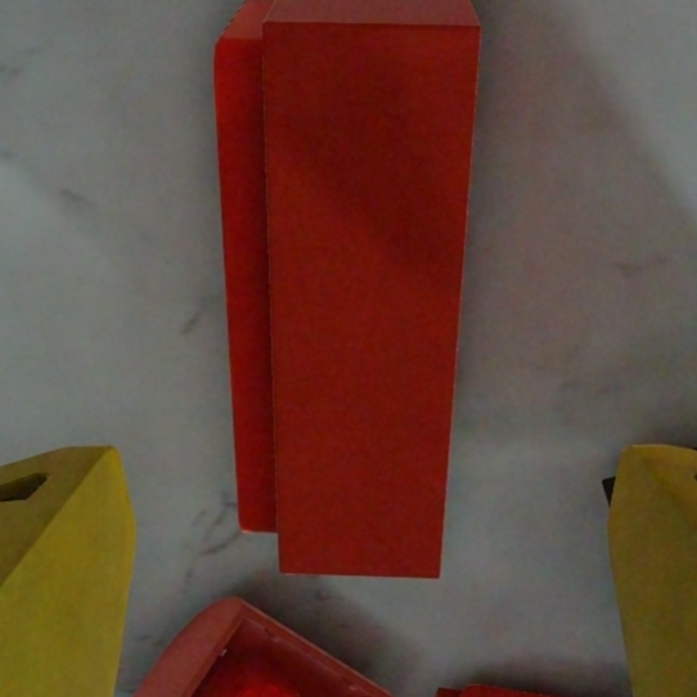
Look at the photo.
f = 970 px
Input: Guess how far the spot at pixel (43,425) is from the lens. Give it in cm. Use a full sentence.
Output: The distance between the lens and the spot at pixel (43,425) is 14 cm.
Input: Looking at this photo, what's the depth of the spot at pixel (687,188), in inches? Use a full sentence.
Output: The spot at pixel (687,188) appears at a camera distance of 5 in.
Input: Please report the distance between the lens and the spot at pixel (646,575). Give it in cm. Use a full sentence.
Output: The camera is separated from the spot at pixel (646,575) by 9 cm.
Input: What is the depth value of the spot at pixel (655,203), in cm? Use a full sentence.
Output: The spot at pixel (655,203) is at a depth of 12 cm.
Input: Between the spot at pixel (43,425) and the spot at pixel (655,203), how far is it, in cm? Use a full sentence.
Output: A straight line from the spot at pixel (655,203) to the spot at pixel (43,425) would be 9 cm long.
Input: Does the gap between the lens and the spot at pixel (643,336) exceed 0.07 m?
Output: Yes
